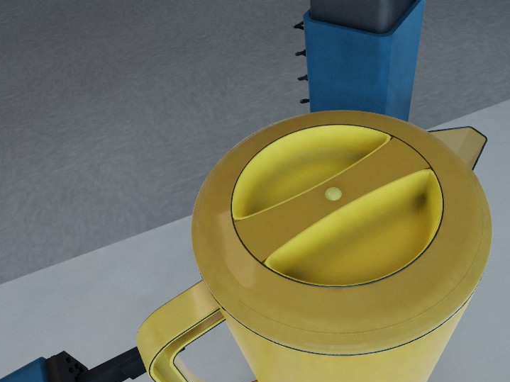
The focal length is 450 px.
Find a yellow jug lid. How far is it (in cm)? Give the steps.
Location: (394, 231)
Opposite edges: (190, 232), (492, 232)
Apparent span = 492 − 190 = 302 px
Real span ≈ 14.0 cm
Depth = focal length × real span ÷ apparent span = 450 × 14.0 ÷ 302 = 20.9 cm
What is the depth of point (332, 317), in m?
0.181
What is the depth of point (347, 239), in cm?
22.2
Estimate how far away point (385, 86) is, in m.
0.670
